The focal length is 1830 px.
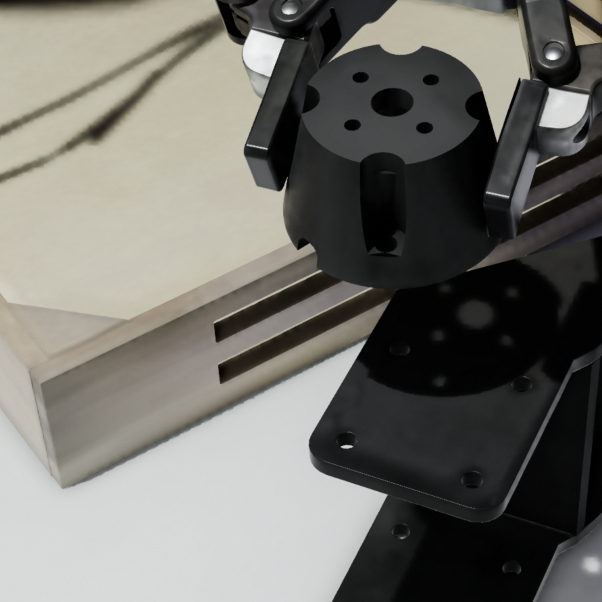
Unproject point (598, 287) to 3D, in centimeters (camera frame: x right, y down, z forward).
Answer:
(8.8, -0.4, 53.8)

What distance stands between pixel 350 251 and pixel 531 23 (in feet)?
0.248

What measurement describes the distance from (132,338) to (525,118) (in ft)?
0.568

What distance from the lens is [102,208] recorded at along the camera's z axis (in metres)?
0.710

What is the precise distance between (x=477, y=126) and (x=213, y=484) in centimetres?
19.4

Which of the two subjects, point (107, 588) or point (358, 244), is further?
point (107, 588)

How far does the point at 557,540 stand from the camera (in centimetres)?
57.6

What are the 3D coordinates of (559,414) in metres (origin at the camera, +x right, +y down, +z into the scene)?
(0.077, 0.034, 0.543)

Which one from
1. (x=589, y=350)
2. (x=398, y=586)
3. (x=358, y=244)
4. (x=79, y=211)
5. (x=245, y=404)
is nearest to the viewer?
(x=358, y=244)

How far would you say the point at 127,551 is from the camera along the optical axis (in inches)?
23.18

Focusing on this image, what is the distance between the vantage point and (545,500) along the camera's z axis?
1.875 ft

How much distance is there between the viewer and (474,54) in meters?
0.771

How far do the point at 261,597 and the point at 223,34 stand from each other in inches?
11.87

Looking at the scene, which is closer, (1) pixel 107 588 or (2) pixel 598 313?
(2) pixel 598 313

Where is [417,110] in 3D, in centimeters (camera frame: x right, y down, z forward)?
(3.0, -4.9, 46.8)

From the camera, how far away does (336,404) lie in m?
0.509

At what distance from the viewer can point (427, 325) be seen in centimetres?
53.0

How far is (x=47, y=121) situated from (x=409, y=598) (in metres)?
0.285

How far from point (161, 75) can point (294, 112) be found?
0.289 metres

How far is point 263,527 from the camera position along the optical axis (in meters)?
0.593

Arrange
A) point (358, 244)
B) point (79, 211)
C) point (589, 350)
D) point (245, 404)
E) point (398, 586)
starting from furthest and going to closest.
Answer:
point (79, 211)
point (245, 404)
point (398, 586)
point (589, 350)
point (358, 244)

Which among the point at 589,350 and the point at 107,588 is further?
the point at 107,588

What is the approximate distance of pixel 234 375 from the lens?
626 millimetres
